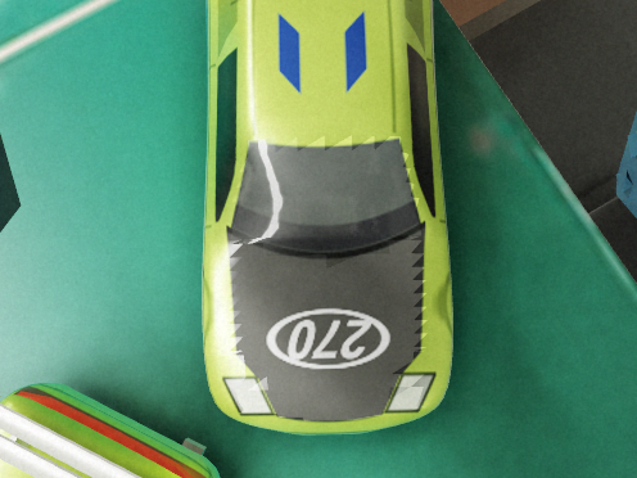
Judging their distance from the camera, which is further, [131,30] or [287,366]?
[131,30]

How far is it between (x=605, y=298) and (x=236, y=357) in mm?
93

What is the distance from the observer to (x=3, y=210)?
9.2 centimetres

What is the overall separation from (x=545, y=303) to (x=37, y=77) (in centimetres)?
14.5

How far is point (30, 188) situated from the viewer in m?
0.166

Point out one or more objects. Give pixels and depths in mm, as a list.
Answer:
- green toy car (319, 180): 130 mm

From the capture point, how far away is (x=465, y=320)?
0.160 metres

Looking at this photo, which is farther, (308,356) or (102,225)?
(102,225)

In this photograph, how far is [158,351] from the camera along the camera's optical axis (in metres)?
0.158

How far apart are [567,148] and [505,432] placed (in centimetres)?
55.5

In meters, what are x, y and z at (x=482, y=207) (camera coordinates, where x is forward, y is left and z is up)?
(0.165, -0.042, 0.008)

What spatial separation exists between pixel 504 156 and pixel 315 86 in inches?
2.51

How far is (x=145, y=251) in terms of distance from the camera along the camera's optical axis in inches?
6.40

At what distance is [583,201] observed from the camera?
628 millimetres

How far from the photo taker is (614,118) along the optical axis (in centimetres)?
65.8

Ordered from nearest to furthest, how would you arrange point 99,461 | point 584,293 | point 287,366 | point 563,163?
point 99,461
point 287,366
point 584,293
point 563,163

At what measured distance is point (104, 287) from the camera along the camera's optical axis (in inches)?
6.33

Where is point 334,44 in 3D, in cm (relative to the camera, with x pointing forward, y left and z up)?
(12.9, -0.3, 3.9)
